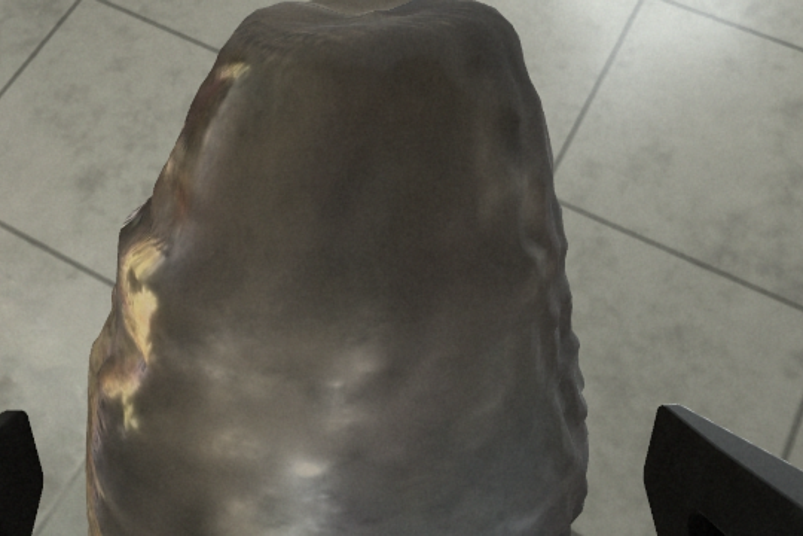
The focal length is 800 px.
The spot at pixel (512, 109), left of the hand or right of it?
Right.

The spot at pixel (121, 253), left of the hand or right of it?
Left.

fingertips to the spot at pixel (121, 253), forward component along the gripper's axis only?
0.7 centimetres.

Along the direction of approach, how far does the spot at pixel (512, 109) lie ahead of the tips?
0.7 centimetres.

